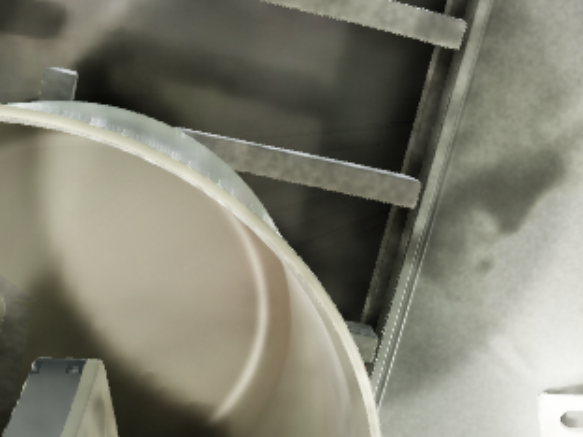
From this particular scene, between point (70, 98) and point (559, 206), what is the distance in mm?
180

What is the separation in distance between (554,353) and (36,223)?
201 millimetres

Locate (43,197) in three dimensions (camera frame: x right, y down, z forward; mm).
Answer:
(-83, -7, 266)

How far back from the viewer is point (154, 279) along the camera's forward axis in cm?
27.6

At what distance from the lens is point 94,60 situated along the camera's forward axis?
12.16 inches

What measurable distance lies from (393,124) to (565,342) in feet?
0.368

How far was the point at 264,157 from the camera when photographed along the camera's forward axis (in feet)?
0.885

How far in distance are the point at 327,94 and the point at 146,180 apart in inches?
3.58

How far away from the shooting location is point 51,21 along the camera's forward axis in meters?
0.304

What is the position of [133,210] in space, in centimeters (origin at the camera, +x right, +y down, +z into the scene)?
(-5.4, -0.3, 27.0)

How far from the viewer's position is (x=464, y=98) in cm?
27.5

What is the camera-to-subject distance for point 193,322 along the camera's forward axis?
281 millimetres

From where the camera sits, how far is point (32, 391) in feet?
0.270

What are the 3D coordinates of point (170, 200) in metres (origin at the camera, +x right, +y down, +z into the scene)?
(-0.041, -0.006, 0.270)

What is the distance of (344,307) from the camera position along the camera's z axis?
0.342 meters

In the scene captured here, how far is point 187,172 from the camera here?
153 millimetres
